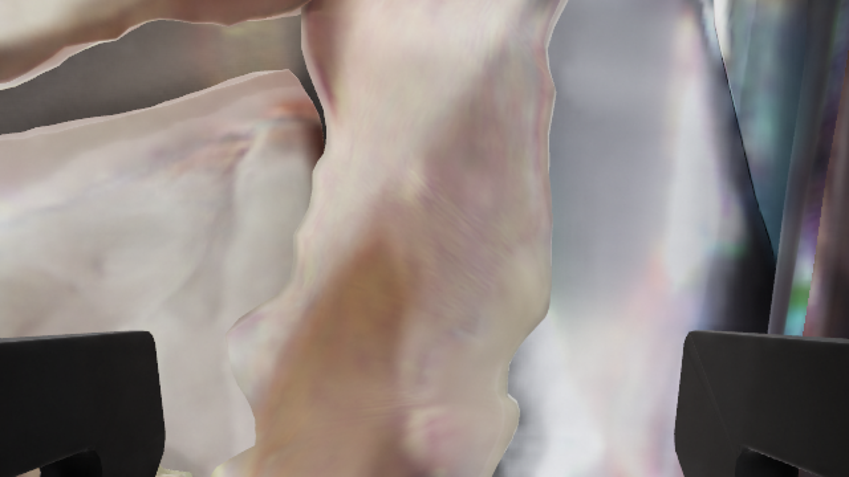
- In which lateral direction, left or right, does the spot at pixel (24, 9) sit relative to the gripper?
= left
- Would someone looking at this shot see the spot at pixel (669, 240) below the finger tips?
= No
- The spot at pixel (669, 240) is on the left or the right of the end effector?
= right
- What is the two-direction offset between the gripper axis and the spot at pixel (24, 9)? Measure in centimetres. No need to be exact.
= 7 left / 4 up
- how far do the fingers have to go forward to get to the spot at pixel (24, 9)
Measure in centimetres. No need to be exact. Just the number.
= 5
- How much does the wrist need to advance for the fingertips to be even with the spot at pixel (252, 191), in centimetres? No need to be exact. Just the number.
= 6
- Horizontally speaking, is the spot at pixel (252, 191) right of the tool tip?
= No
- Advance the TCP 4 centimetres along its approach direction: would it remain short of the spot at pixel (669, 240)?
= Yes
